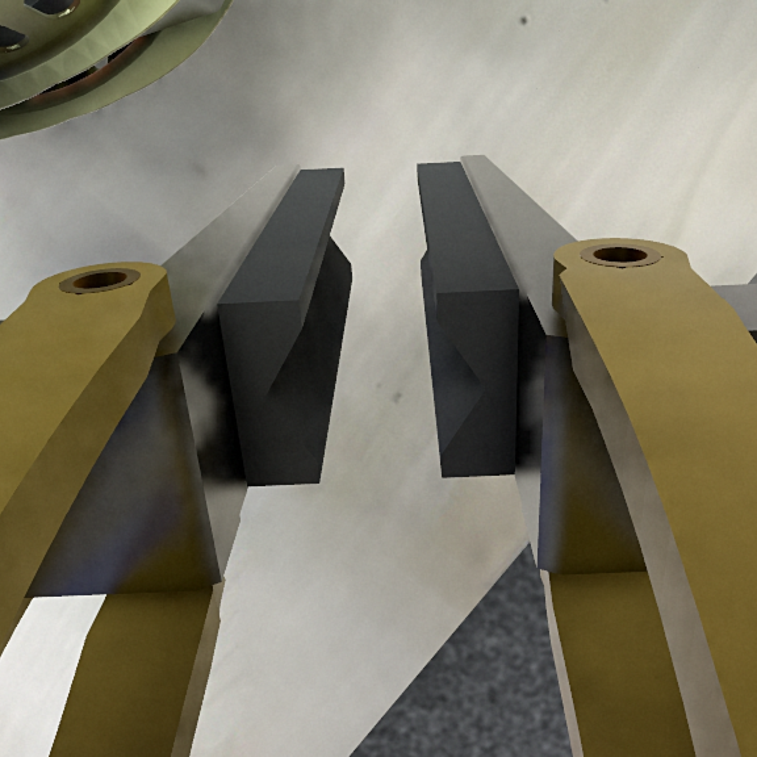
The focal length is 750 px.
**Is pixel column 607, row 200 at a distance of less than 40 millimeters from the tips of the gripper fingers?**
no

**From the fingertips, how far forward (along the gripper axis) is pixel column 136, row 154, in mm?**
Around 67 millimeters to go.

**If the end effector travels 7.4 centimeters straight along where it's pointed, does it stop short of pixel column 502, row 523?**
no

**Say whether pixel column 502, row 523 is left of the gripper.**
no

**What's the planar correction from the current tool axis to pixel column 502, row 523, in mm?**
It's 32 millimeters to the right and 94 millimeters down.

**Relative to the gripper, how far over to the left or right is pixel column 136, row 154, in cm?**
Probably 6.4 centimeters to the left.

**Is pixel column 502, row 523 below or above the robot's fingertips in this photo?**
In the photo, pixel column 502, row 523 is below the robot's fingertips.

